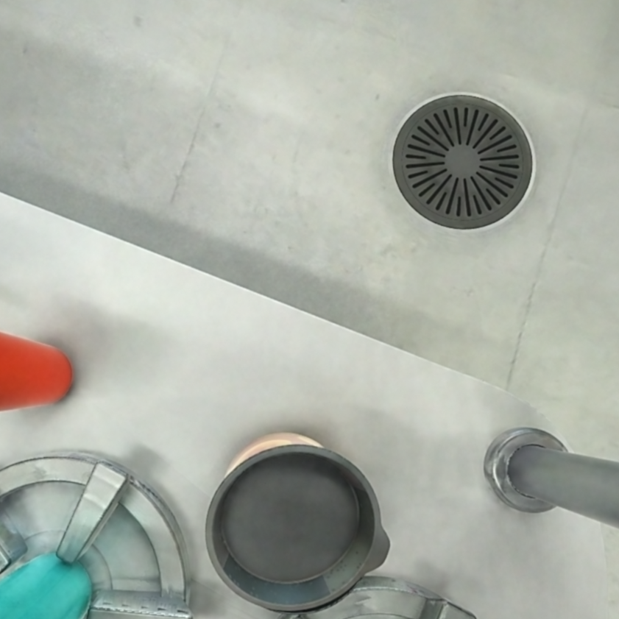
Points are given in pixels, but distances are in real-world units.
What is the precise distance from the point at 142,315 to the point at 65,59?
28.73 inches

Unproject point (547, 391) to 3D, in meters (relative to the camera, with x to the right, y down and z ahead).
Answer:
(0.369, 0.139, 0.716)

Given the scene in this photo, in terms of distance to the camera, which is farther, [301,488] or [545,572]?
[545,572]

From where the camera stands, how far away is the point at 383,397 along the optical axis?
22.4 centimetres

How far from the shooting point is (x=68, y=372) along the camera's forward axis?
195 mm

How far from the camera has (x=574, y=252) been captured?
0.767m

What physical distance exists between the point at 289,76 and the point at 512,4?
1.306ft

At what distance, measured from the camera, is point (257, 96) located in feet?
2.437

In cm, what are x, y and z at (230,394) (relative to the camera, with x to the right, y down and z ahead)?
(-4.3, 4.6, 21.2)

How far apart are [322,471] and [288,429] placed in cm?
5.9

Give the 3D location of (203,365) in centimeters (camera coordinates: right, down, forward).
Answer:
(-5.8, 3.1, 21.3)

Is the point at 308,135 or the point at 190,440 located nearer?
the point at 190,440

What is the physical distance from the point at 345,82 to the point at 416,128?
0.141 m

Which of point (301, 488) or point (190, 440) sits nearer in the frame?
point (301, 488)

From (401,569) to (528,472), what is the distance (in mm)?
78

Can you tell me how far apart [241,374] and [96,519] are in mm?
98

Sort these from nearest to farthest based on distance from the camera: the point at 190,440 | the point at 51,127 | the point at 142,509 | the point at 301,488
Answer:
the point at 301,488 < the point at 142,509 < the point at 190,440 < the point at 51,127

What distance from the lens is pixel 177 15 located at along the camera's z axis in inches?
29.53

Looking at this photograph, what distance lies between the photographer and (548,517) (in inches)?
8.83

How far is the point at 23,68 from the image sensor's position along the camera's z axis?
2.279ft

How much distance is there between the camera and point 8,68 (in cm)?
69.1

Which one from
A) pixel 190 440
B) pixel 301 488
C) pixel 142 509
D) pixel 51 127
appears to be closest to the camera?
pixel 301 488

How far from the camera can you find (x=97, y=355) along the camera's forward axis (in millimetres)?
206
